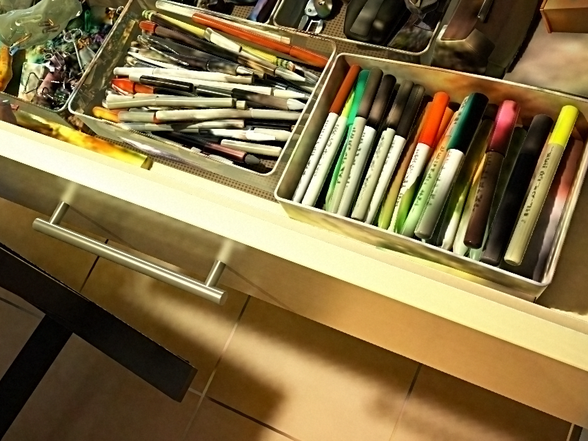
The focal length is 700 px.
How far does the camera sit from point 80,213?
2.097ft

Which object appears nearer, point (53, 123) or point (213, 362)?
point (53, 123)

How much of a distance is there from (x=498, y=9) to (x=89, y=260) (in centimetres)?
113.9

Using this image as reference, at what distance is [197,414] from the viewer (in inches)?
52.55

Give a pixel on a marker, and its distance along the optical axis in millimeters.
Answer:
(564, 131), 546 millimeters

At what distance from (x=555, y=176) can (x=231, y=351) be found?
2.944ft

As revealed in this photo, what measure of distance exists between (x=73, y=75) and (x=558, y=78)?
46.2 centimetres

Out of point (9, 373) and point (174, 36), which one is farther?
point (9, 373)

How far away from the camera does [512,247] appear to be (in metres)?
0.517

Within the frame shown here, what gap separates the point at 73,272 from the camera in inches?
59.65

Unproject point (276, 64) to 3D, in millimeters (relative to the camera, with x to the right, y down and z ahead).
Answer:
(-17, -145, 655)

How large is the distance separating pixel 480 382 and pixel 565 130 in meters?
0.209

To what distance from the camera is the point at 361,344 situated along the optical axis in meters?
1.312

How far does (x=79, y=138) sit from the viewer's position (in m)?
0.704

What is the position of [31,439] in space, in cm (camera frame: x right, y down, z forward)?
(-52.2, 43.5, 139.5)

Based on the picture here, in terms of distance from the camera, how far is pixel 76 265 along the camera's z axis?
1520 millimetres

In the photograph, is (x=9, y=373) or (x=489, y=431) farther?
(x=9, y=373)

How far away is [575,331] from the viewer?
39.3 cm
